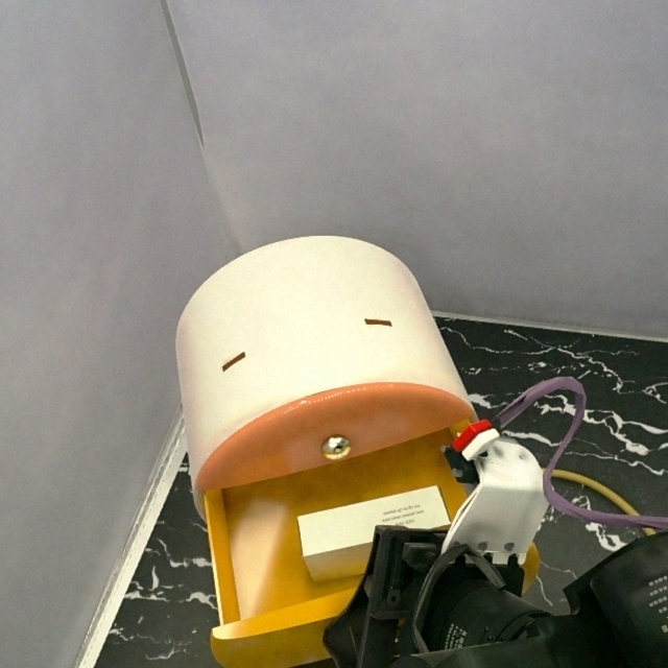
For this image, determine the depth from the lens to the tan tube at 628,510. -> 674 mm from the camera.
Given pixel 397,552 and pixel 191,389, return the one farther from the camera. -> Pixel 191,389, it's more distant.
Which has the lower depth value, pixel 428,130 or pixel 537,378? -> Pixel 428,130, I think.
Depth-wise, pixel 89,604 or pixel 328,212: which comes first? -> The nearer one is pixel 89,604.
